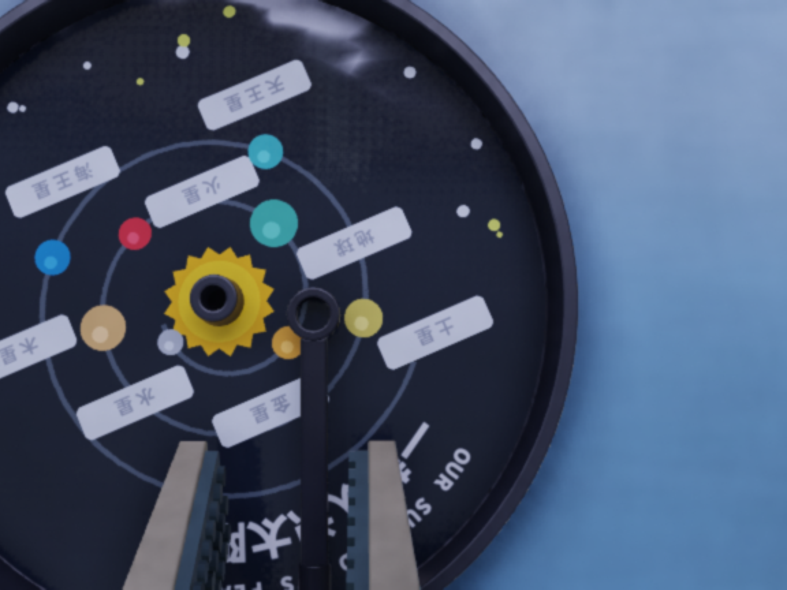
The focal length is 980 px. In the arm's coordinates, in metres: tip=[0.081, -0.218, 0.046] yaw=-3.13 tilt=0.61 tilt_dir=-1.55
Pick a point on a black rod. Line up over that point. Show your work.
Black rod: pixel (313, 497)
Spot straight below the gripper: (296, 490)
Error right in the image: about 0.003 m
Error up in the image: about -0.001 m
Image right, in the arm's axes = (cos(yaw), sin(yaw)) = (cos(-3.13), sin(-3.13)) = (-1.000, -0.012)
Image up, in the arm's axes = (-sin(yaw), cos(yaw)) = (0.012, -1.000)
Move = error right * image right + error up * image up = 0.003 * (-1.000, -0.012) + (-0.001) * (0.012, -1.000) = (-0.003, 0.001) m
New position = tip + move = (0.081, -0.218) + (-0.003, 0.001) = (0.078, -0.217) m
Length of the move = sqrt((-0.003)^2 + 0.001^2) = 0.003 m
Lined up already (within 0.02 m)? 0.003 < 0.02, so yes
